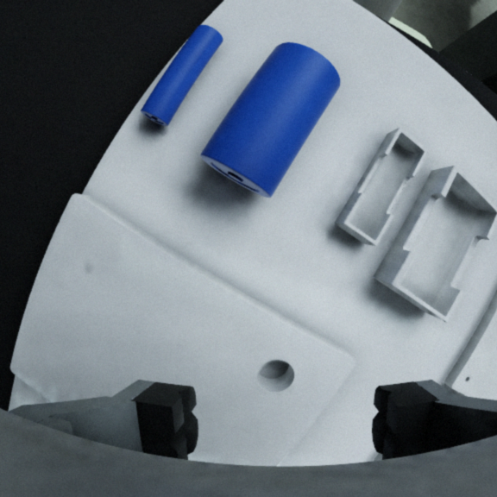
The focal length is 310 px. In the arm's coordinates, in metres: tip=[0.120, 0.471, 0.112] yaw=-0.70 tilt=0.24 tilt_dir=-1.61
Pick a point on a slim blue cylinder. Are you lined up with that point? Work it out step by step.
Slim blue cylinder: at (200, 42)
Where the gripper would land: (264, 334)
Offset right in the image ≈ -0.028 m
Offset up in the image ≈ 0.129 m
Image right, in the arm's axes = (cos(yaw), sin(yaw)) = (cos(-0.70), sin(-0.70)) = (0.765, -0.644)
Image up, in the arm's axes = (-sin(yaw), cos(yaw)) = (0.644, 0.765)
Move = offset right × image right + offset up × image up = -0.028 × (0.765, -0.644) + 0.129 × (0.644, 0.765) = (0.062, 0.117) m
Goal = tip + move = (0.120, 0.471) + (0.062, 0.117) = (0.182, 0.588) m
Distance to move = √(0.062² + 0.117²) = 0.132 m
Lined up (within 0.02 m)? 0.132 ≥ 0.02, so no
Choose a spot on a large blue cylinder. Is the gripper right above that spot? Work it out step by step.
Large blue cylinder: at (271, 129)
Where the gripper would land: (264, 334)
Offset right in the image ≈ 0.002 m
Offset up in the image ≈ 0.081 m
Image right, in the arm's axes = (cos(yaw), sin(yaw)) = (cos(-0.70), sin(-0.70)) = (0.765, -0.644)
Image up, in the arm's axes = (-sin(yaw), cos(yaw)) = (0.644, 0.765)
Move = offset right × image right + offset up × image up = 0.002 × (0.765, -0.644) + 0.081 × (0.644, 0.765) = (0.054, 0.061) m
Goal = tip + move = (0.120, 0.471) + (0.054, 0.061) = (0.174, 0.532) m
Distance to move = √(0.054² + 0.061²) = 0.081 m
Lined up (within 0.02 m)? 0.081 ≥ 0.02, so no
